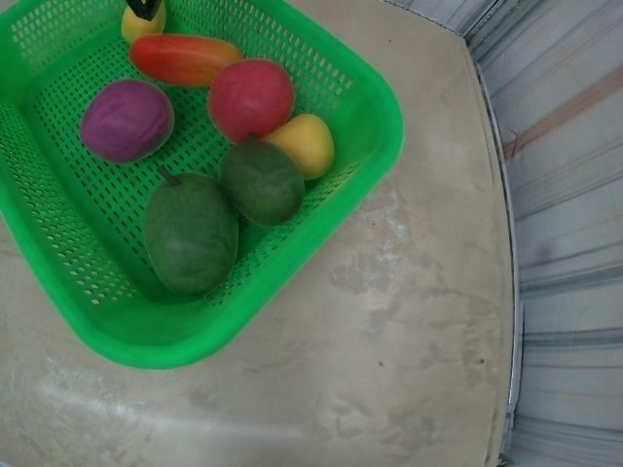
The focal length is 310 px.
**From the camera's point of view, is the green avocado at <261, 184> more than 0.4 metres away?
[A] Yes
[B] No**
B

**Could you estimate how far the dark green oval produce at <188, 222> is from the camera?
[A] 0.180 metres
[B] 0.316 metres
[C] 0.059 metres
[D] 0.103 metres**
A

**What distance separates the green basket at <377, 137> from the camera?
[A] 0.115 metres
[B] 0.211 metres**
B

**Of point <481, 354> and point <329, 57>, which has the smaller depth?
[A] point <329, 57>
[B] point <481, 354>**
A

